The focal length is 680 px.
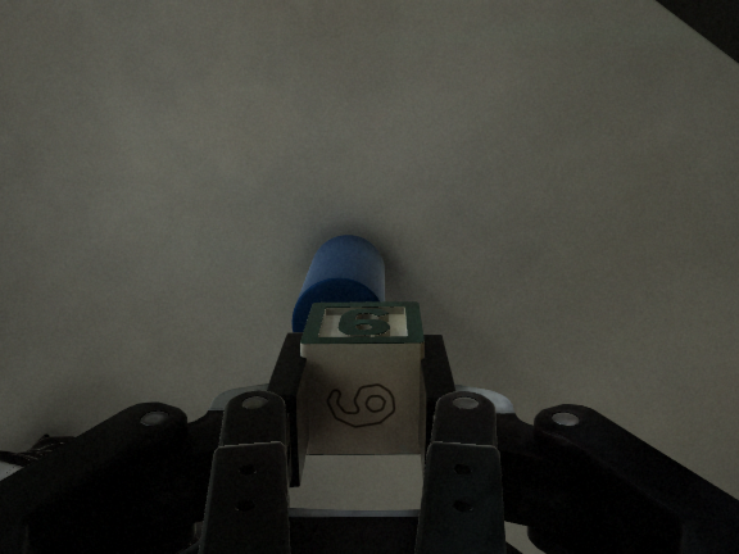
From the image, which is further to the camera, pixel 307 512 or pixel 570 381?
pixel 570 381

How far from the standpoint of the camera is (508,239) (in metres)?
0.261

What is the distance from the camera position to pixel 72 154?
254mm

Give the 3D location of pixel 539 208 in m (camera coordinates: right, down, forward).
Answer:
(0.065, -0.026, 0.258)

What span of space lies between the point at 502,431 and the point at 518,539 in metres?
0.190

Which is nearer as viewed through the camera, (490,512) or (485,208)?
(490,512)

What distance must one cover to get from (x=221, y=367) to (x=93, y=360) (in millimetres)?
52

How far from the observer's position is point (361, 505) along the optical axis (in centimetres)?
29.7

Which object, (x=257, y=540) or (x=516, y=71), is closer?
(x=257, y=540)

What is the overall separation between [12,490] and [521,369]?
0.678 feet

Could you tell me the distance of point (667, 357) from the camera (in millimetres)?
275

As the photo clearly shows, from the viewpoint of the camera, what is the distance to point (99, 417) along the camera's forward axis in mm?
286

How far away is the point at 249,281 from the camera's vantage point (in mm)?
268

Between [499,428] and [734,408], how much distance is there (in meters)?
0.193

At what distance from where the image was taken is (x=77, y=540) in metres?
0.112

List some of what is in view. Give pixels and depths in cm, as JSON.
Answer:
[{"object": "number cube", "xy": [362, 339], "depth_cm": 16.3}]

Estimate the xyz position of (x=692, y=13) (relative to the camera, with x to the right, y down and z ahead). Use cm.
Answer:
(43.3, -35.4, 91.0)

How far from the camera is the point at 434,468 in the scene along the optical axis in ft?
0.347
